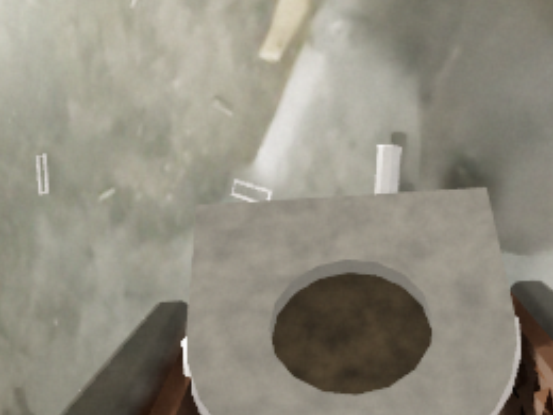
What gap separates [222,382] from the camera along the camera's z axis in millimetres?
66

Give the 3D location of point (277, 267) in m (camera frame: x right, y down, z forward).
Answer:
(0.000, 0.005, 0.074)

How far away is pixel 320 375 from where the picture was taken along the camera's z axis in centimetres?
6.8

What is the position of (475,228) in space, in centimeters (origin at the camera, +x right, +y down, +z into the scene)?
(1.9, 0.2, 7.5)

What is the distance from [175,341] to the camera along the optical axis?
0.08m

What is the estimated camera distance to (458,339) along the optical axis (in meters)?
0.07

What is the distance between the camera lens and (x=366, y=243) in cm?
7.5

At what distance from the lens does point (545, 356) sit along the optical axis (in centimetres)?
6.3

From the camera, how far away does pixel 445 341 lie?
66mm

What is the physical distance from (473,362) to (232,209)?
28mm

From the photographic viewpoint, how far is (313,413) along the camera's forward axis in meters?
0.06

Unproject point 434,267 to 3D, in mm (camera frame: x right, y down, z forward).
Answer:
(14, 5, 72)

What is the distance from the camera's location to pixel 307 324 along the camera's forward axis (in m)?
0.07
